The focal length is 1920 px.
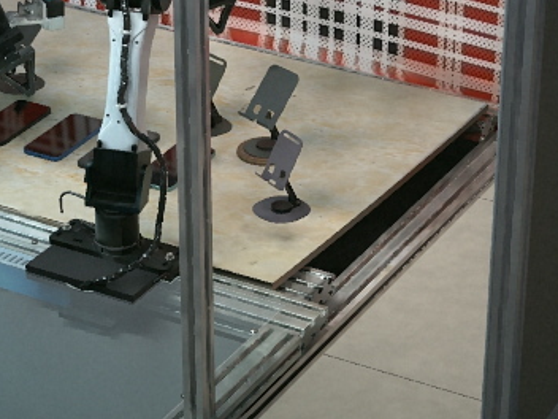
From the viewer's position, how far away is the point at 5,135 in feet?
10.219

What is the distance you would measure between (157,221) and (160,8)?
0.296 metres

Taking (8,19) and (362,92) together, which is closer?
(8,19)

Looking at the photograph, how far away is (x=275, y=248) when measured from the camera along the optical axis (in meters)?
2.806

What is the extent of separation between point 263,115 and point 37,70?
1.717 feet

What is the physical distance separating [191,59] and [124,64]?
1.626 feet

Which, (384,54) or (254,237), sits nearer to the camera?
(254,237)

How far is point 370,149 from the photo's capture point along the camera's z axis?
10.143ft

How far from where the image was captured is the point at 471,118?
3.200 metres

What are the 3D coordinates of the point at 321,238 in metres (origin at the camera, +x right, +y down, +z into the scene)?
(0.062, 0.043, 2.831)

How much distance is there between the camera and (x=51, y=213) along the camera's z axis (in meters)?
2.903

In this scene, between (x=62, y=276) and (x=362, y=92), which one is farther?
(x=362, y=92)

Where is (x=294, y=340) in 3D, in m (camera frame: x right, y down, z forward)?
(0.020, 0.177, 2.607)

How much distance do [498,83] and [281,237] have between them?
637 millimetres

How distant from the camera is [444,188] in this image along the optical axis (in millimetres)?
3115

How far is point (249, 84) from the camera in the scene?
331.4 centimetres

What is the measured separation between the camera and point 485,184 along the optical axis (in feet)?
10.325

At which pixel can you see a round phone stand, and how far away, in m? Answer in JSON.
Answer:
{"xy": [286, 157], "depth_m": 2.865}
